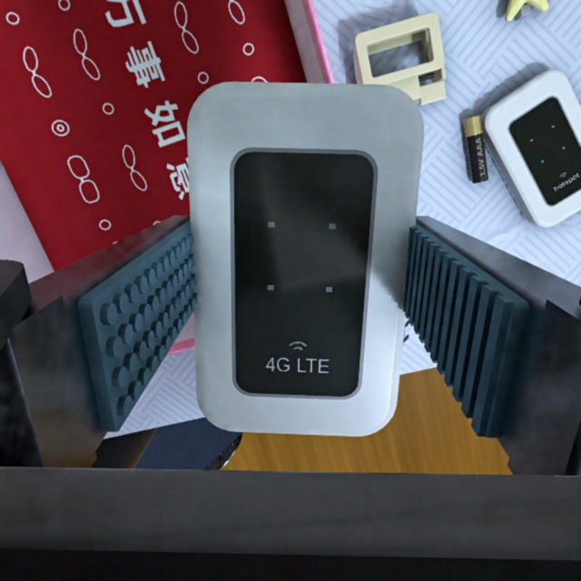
Assess if the spot at [223, 36] is at a larger distance from the camera than the white wifi router at [287, 256].
Yes
How far into the scene is the spot at [123, 165], counting from the camera?
26.9 cm
Calculate the distance from the spot at [223, 36] to the white wifi router at [287, 256].
21.5 cm
